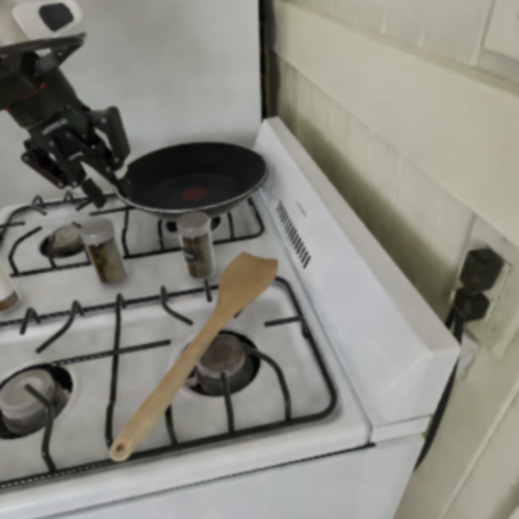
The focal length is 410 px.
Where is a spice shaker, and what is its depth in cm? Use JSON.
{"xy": [199, 245], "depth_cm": 54.8}
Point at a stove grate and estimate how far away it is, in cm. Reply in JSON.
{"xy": [287, 420], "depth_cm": 40.8}
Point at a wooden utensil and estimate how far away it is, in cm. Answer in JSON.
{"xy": [231, 297], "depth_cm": 49.9}
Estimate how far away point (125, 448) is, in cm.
35.4
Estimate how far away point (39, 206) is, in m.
0.81
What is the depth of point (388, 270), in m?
0.42
